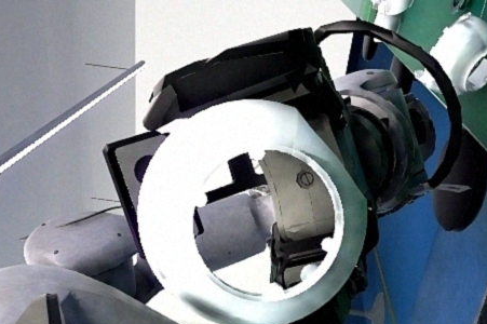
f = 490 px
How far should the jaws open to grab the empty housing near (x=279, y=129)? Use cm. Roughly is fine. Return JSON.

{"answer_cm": 6}

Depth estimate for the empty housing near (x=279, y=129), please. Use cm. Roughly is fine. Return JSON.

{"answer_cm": 14}

